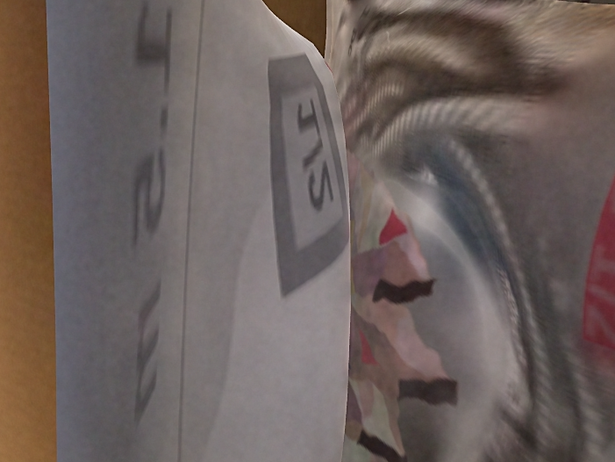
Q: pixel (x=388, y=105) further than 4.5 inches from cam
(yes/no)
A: yes
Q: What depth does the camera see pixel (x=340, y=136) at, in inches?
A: 4.5 inches
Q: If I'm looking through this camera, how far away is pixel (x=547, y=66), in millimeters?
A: 124 millimeters
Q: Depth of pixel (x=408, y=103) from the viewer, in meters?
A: 0.165 meters
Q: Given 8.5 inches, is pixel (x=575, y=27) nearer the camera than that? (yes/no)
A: yes
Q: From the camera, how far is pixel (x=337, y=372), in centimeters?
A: 10.3 centimeters
